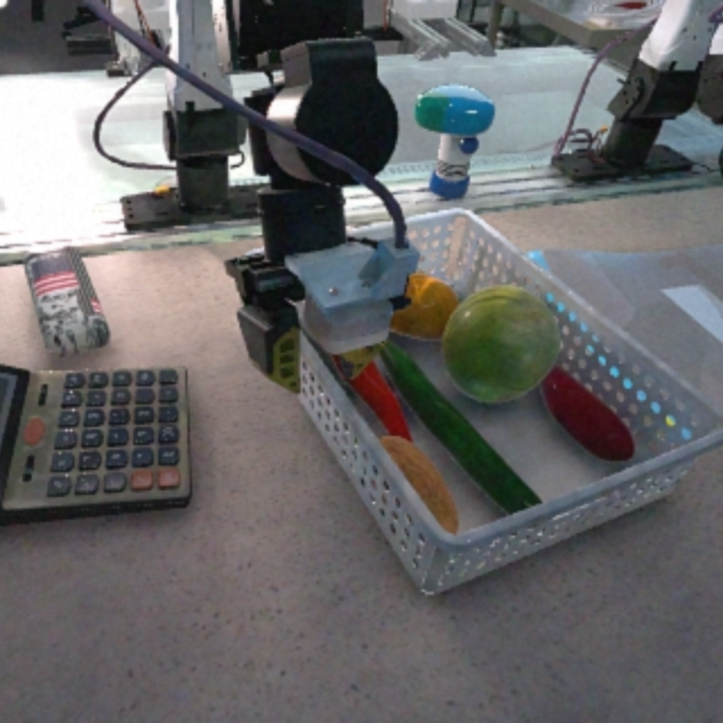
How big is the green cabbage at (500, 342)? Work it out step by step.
Real span ≈ 9.8 cm
Edge pixels: (456, 387), (542, 301)
Span in pixels = sqrt((542 - 456)^2 + (387 - 301)^2) = 122 px
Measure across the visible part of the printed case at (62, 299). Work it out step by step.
Real span ≈ 5.8 cm
Edge pixels: (34, 308), (94, 291)
Span in pixels = sqrt((94 - 34)^2 + (308 - 291)^2) = 62 px
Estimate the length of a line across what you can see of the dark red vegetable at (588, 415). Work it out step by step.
Real span ≈ 3.9 cm
Edge pixels: (571, 435), (603, 399)
Span in pixels = sqrt((603 - 571)^2 + (435 - 399)^2) = 48 px
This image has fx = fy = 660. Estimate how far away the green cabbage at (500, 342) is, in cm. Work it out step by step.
Distance from the camera = focal length * real span / span in pixels = 660 * 9.8 / 122 = 53.0 cm
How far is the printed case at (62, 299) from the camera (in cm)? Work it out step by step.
Distance from the camera = focal length * real span / span in pixels = 660 * 5.8 / 62 = 61.7 cm
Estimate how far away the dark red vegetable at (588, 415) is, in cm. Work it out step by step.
Distance from the camera = focal length * real span / span in pixels = 660 * 3.9 / 48 = 53.6 cm
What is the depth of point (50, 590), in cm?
43.6
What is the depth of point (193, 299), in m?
0.68
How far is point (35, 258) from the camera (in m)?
0.68
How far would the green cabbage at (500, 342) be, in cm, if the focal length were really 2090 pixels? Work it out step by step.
Distance from the camera = focal length * real span / span in pixels = 2090 * 9.8 / 122 = 167.9 cm
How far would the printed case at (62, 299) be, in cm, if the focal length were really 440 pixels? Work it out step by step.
Distance from the camera = focal length * real span / span in pixels = 440 * 5.8 / 62 = 41.2 cm
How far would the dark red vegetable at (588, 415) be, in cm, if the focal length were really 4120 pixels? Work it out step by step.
Distance from the camera = focal length * real span / span in pixels = 4120 * 3.9 / 48 = 334.8 cm
